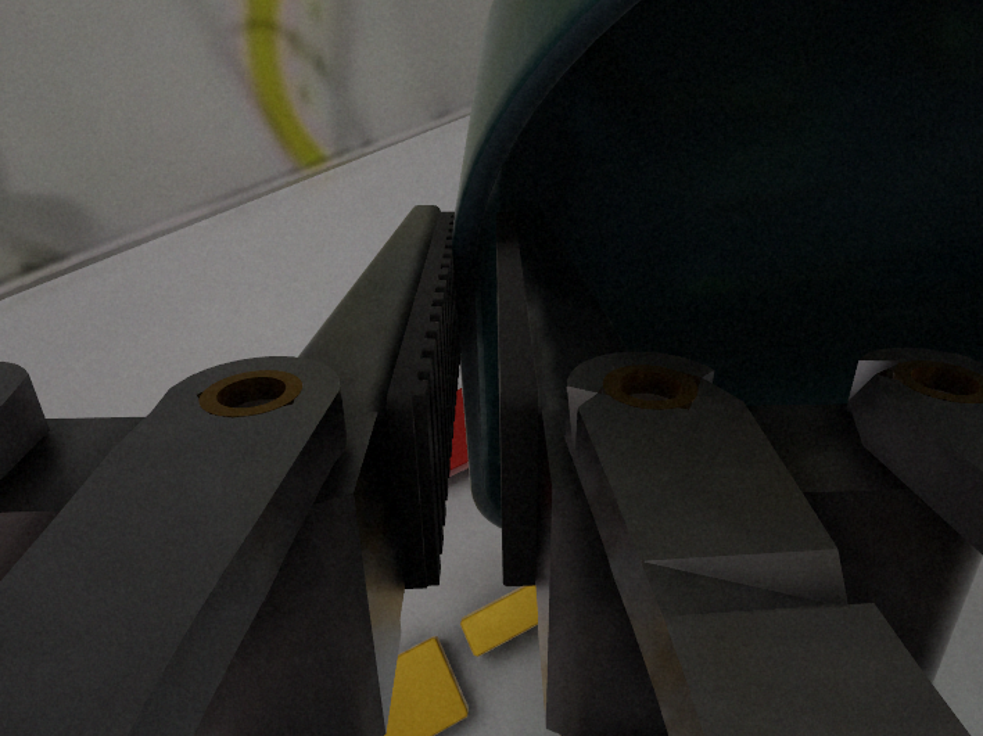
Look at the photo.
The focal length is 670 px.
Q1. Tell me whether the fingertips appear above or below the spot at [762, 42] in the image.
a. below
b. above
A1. a

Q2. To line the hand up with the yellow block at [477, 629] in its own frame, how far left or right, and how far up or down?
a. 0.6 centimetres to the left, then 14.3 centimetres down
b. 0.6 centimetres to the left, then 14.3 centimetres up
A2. a

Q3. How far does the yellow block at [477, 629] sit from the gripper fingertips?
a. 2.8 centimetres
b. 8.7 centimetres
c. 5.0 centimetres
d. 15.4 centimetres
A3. d

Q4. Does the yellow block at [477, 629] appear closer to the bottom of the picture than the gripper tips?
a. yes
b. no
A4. a

